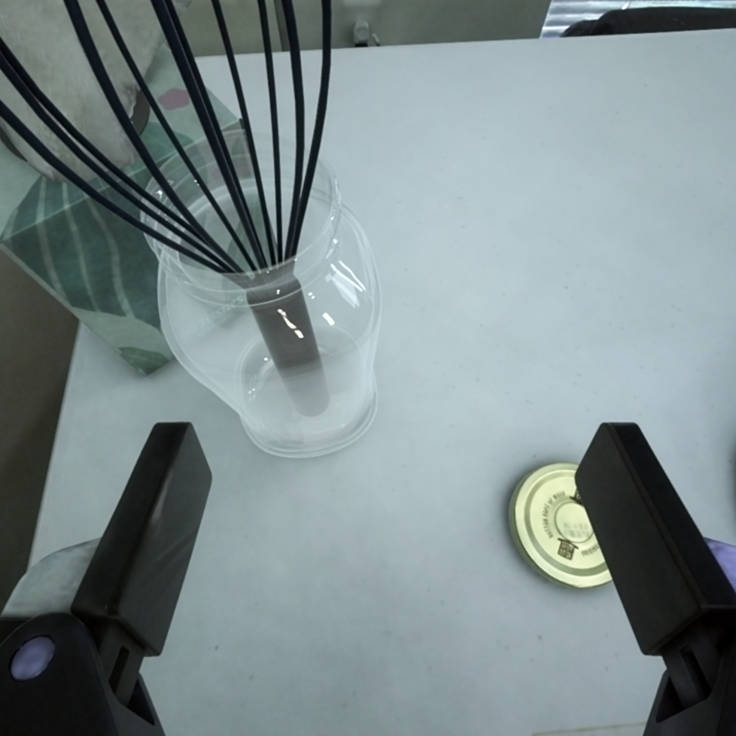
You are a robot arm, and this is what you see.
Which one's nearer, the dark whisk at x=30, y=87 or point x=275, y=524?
the dark whisk at x=30, y=87
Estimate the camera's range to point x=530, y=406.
286 mm
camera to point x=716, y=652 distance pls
65 mm
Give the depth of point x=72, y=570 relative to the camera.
73 mm
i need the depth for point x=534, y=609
240 mm
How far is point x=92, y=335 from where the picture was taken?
309 mm
